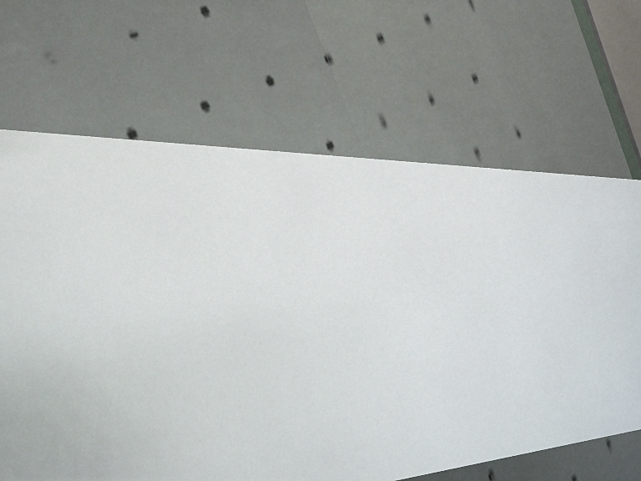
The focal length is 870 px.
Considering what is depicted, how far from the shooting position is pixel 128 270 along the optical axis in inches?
8.81

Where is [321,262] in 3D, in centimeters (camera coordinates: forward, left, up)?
(26.3, 0.0, -0.7)

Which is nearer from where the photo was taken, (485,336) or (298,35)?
(485,336)

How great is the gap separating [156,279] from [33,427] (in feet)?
0.160

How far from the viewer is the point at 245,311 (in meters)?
0.244

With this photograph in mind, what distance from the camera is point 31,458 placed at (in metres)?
0.203

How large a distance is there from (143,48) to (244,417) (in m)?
0.198

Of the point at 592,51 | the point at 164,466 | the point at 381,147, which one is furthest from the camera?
the point at 592,51

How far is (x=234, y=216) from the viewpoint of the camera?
9.67 inches

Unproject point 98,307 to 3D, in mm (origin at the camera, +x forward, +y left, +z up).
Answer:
(218, 56, -17)

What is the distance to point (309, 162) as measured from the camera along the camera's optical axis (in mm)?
264

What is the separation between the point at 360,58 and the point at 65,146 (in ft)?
0.860

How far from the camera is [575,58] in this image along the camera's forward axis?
57.0 centimetres

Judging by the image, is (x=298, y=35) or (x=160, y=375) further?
(x=298, y=35)

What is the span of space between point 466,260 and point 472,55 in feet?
0.787

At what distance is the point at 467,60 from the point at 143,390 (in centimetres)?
34.3

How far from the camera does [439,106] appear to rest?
487 mm

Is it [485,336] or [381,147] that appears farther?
[381,147]

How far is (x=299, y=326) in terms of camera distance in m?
0.255

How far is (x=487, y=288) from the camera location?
0.306 metres

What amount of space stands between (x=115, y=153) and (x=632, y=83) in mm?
477

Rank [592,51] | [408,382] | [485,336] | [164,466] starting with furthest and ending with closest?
[592,51], [485,336], [408,382], [164,466]

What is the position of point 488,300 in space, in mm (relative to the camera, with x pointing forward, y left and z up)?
(306, -59, -21)
